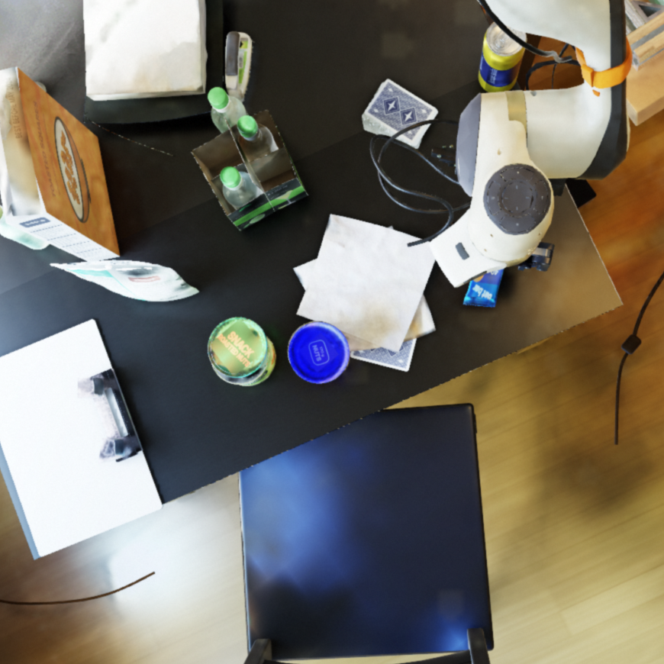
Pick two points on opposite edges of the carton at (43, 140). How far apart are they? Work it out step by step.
Actual size ≈ 23.0 cm
Edge pixels: (32, 80), (65, 250)
Size in the image = sqrt((65 - 32)^2 + (250 - 80)^2) = 173 px
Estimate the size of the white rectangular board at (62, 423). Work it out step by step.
Actual size ≈ 30.3 cm
Edge pixels: (33, 343), (102, 532)
Size in the image = sqrt((102 - 33)^2 + (532 - 343)^2) = 201 px
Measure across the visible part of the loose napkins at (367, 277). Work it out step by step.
Actual size ≈ 16.7 cm
Edge pixels: (347, 333), (386, 227)
Size in the image = sqrt((386 - 347)^2 + (333 - 227)^2) = 113 px
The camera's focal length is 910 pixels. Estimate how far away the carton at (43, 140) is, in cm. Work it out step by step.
Distance from the camera = focal length * actual size / size in the image = 910 * 23.0 / 173 = 121.0 cm
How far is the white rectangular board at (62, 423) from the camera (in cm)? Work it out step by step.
Distance from the camera = focal length * actual size / size in the image = 910 * 30.3 / 201 = 137.2 cm
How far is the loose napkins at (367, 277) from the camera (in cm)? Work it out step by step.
Distance from the camera = focal length * actual size / size in the image = 910 * 16.7 / 113 = 134.5 cm
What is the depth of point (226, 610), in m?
2.050
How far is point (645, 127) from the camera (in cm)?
206.5
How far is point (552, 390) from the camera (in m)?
2.029
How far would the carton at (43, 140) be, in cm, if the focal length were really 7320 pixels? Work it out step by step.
Distance from the camera = focal length * actual size / size in the image = 7320 * 23.0 / 173 = 973.2 cm
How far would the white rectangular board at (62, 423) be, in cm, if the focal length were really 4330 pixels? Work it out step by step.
Distance from the camera = focal length * actual size / size in the image = 4330 * 30.3 / 201 = 652.7 cm
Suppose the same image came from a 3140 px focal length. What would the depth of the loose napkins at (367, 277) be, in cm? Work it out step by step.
Distance from the camera = focal length * actual size / size in the image = 3140 * 16.7 / 113 = 464.1 cm
